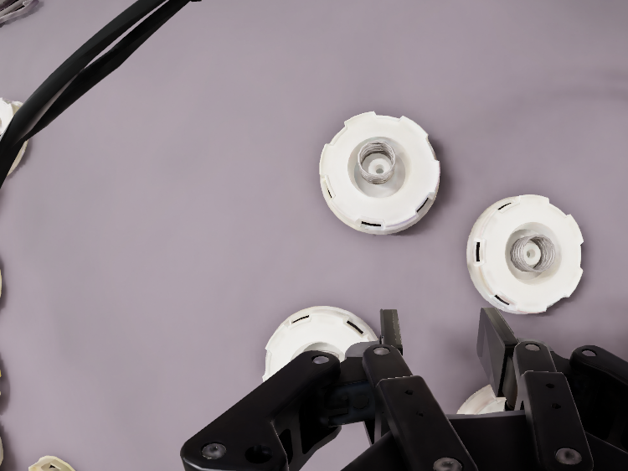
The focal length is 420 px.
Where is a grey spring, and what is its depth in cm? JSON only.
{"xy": [522, 268], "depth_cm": 20.4}
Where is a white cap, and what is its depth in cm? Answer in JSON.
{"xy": [522, 214], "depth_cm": 20.3}
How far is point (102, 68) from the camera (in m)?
0.080
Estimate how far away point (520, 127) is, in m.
0.221
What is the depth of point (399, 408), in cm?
9.0
